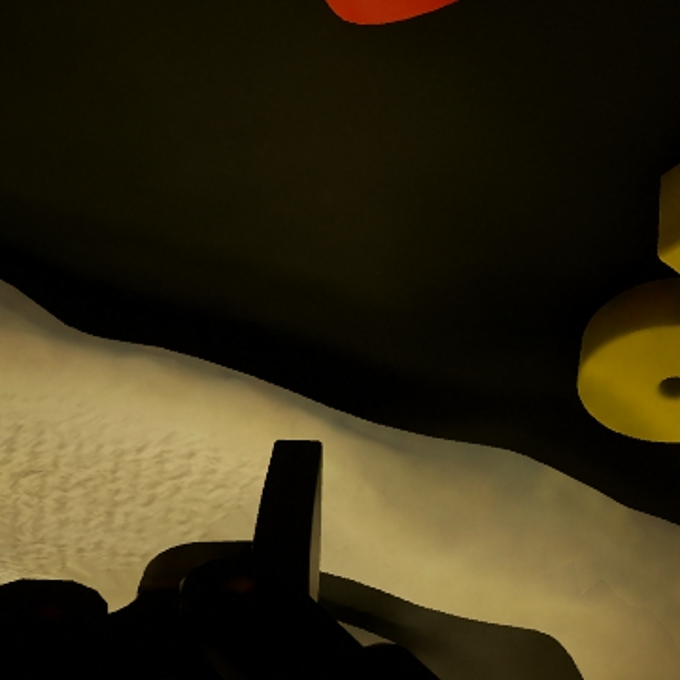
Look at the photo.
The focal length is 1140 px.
how far do the fingers have to go forward to get to the spot at pixel (390,493)
Answer:
approximately 3.3 centimeters
am i left of the spot at pixel (329,350)
Yes or no?
Answer:
no
Gripper-frame vertical error to the spot at pixel (390,493)?
Answer:
down: 1.7 centimeters
Distance the end effector must still advance to draw even with the spot at pixel (329,350)?
Answer:
approximately 5.9 centimeters
